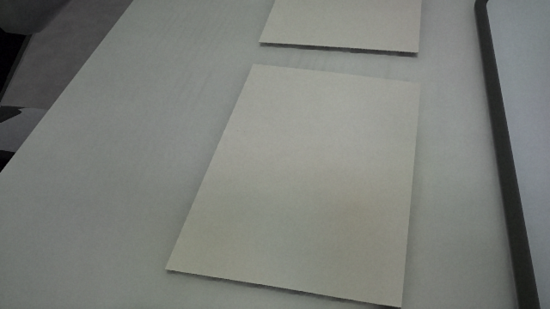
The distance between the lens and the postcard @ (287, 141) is 29.0 cm.
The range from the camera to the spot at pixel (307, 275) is 23.3 cm.
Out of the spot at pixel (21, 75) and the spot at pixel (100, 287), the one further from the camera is the spot at pixel (21, 75).
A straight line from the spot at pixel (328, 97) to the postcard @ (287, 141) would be 4.0 cm long.
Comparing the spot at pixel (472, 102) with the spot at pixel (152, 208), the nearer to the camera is the spot at pixel (152, 208).
